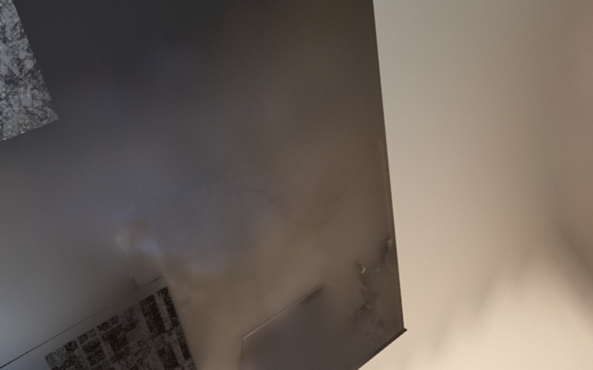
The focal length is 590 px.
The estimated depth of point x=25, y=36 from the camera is 1.2 metres.
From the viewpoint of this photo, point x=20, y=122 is 1.3 metres away.
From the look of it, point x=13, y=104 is 1.3 metres from the camera.
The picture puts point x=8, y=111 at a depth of 1.3 metres.
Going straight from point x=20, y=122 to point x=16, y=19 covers 0.2 metres.
